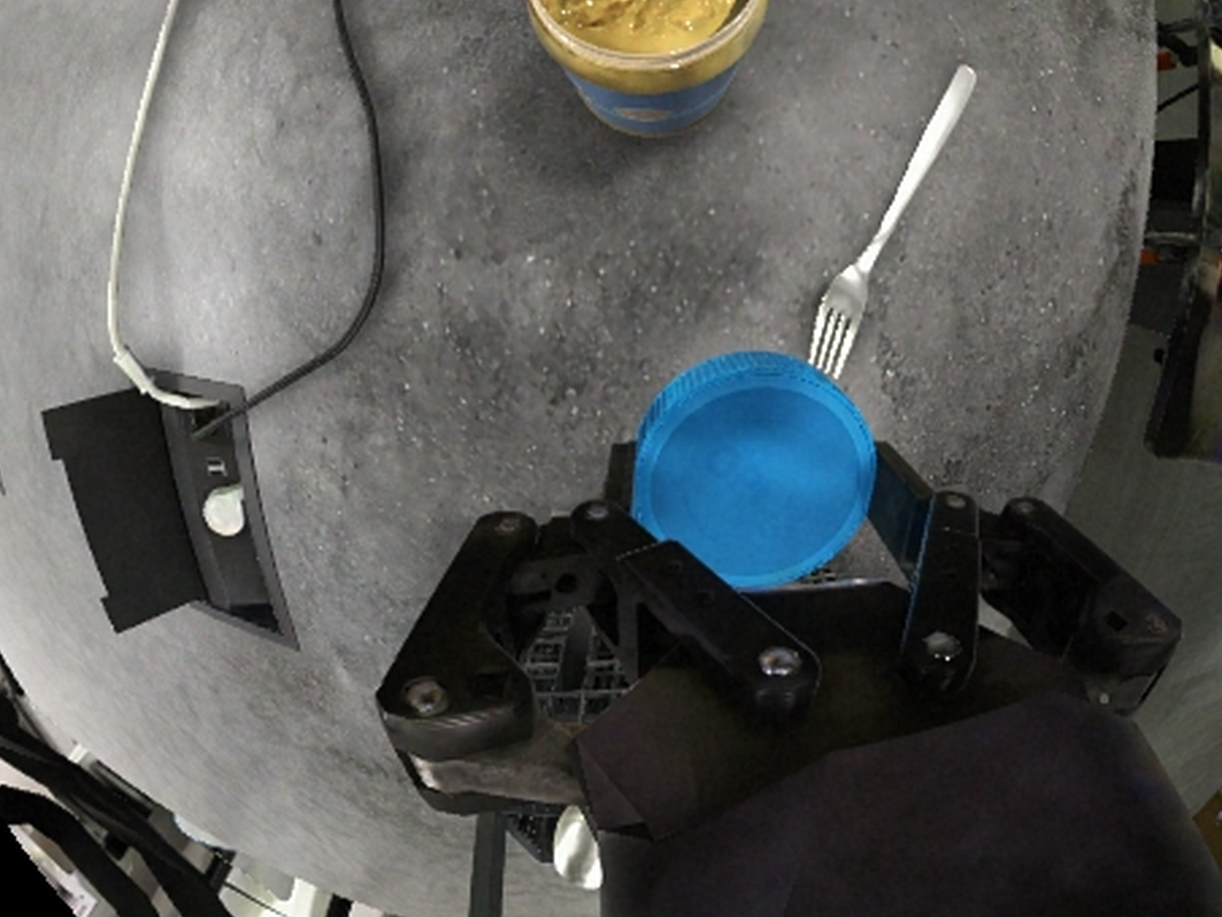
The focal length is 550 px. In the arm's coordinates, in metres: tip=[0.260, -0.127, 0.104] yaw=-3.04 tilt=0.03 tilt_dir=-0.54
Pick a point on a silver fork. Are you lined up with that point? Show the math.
Silver fork: at (963, 82)
Where the gripper would land: (717, 367)
Gap right in the image ~ 0.127 m
Gap up in the image ~ 0.160 m
Image right, in the arm's axes = (cos(yaw), sin(yaw)) = (cos(-3.04), sin(-3.04)) = (-0.995, -0.101)
Image up, in the arm's axes = (-sin(yaw), cos(yaw)) = (0.101, -0.995)
Move = gap right * image right + gap up * image up = 0.127 * (-0.995, -0.101) + 0.160 * (0.101, -0.995) = (-0.110, -0.172) m
Target = tip + move = (0.260, -0.127) + (-0.110, -0.172) = (0.150, -0.299) m
Distance to move = sqrt((-0.110)**2 + (-0.172)**2) = 0.204 m
Lined up (within 0.02 m)? 0.204 >= 0.02, so no
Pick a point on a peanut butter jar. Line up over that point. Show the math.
Peanut butter jar: at (669, 9)
Where the gripper would land: (717, 367)
Gap right in the image ~ -0.028 m
Gap up in the image ~ 0.138 m
Image right, in the arm's axes = (cos(yaw), sin(yaw)) = (cos(-3.04), sin(-3.04)) = (-0.995, -0.101)
Image up, in the arm's axes = (-sin(yaw), cos(yaw)) = (0.101, -0.995)
Move = gap right * image right + gap up * image up = -0.028 * (-0.995, -0.101) + 0.138 * (0.101, -0.995) = (0.042, -0.134) m
Target = tip + move = (0.260, -0.127) + (0.042, -0.134) = (0.302, -0.261) m
Distance to move = sqrt(0.042**2 + (-0.134)**2) = 0.140 m
Lined up before moving (within 0.02 m)? 0.140 >= 0.02, so no
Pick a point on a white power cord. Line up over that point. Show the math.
White power cord: at (128, 366)
Where the gripper would land: (717, 367)
Gap right in the image ~ -0.389 m
Gap up in the image ~ 0.006 m
Image right, in the arm's axes = (cos(yaw), sin(yaw)) = (cos(-3.04), sin(-3.04)) = (-0.995, -0.101)
Image up, in the arm's axes = (-sin(yaw), cos(yaw)) = (0.101, -0.995)
Move = gap right * image right + gap up * image up = -0.389 * (-0.995, -0.101) + 0.006 * (0.101, -0.995) = (0.388, 0.033) m
Target = tip + move = (0.260, -0.127) + (0.388, 0.033) = (0.648, -0.094) m
Distance to move = sqrt(0.388**2 + 0.033**2) = 0.389 m
Lined up before moving (within 0.02 m)? 0.389 >= 0.02, so no
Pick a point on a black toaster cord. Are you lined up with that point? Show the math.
Black toaster cord: at (206, 415)
Where the gripper would land: (717, 367)
Gap right in the image ~ -0.347 m
Gap up in the image ~ -0.040 m
Image right, in the arm's axes = (cos(yaw), sin(yaw)) = (cos(-3.04), sin(-3.04)) = (-0.995, -0.101)
Image up, in the arm's axes = (-sin(yaw), cos(yaw)) = (0.101, -0.995)
Move = gap right * image right + gap up * image up = -0.347 * (-0.995, -0.101) + (-0.040) * (0.101, -0.995) = (0.341, 0.075) m
Target = tip + move = (0.260, -0.127) + (0.341, 0.075) = (0.601, -0.052) m
Distance to move = sqrt(0.341**2 + 0.075**2) = 0.349 m
Lined up (within 0.02 m)? 0.349 >= 0.02, so no
